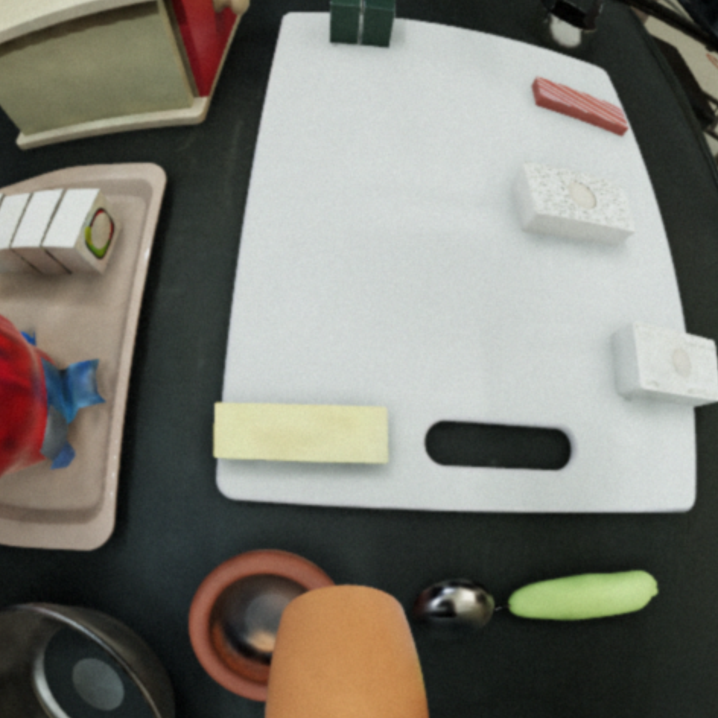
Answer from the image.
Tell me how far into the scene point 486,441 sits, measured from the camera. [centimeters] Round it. 21 cm.
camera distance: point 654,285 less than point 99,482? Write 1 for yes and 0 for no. 0
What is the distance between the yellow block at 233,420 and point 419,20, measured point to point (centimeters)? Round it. 35 cm.
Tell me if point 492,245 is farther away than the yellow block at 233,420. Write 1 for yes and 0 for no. 1
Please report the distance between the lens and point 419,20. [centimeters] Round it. 30 cm.
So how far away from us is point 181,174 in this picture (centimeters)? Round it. 24 cm.
